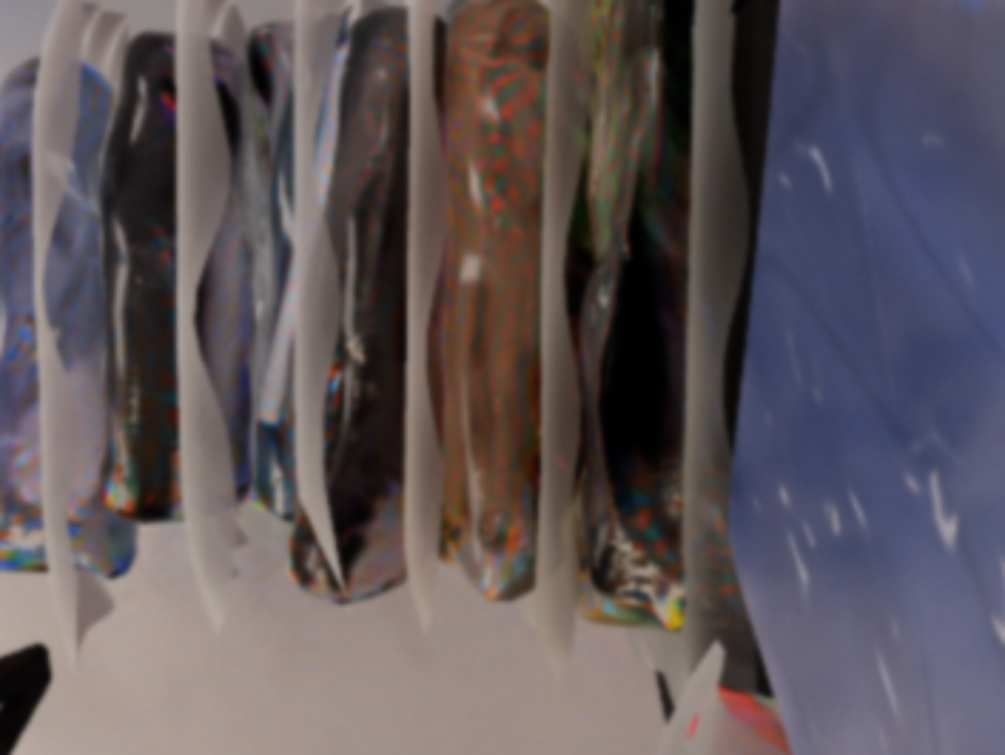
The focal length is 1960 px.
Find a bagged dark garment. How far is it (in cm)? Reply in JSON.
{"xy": [206, 334], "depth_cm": 60.0}
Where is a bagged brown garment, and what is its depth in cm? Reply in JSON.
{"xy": [511, 274], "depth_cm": 55.6}
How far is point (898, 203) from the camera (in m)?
0.26
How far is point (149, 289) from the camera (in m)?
0.59
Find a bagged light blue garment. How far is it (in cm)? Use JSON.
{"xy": [283, 388], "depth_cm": 59.8}
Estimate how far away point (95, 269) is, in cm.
62.3
